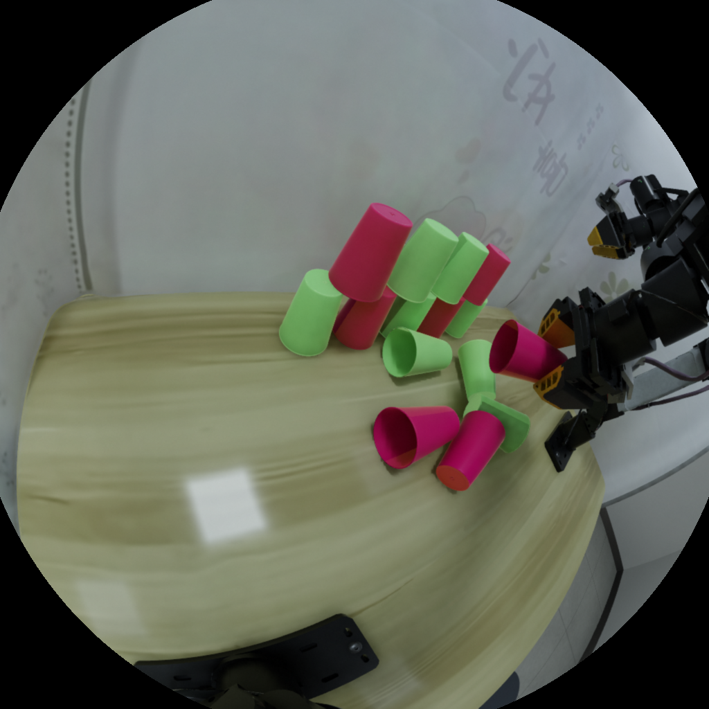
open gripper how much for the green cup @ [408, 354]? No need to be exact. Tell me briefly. About 6 cm, judging by the image.
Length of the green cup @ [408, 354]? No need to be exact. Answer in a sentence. I make the green cup @ [408, 354] about 9 cm.
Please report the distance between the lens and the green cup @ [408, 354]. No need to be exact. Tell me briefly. Close to 35 cm.
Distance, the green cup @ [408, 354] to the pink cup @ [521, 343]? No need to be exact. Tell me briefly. Close to 16 cm.
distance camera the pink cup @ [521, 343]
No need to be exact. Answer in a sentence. That's 22 cm.
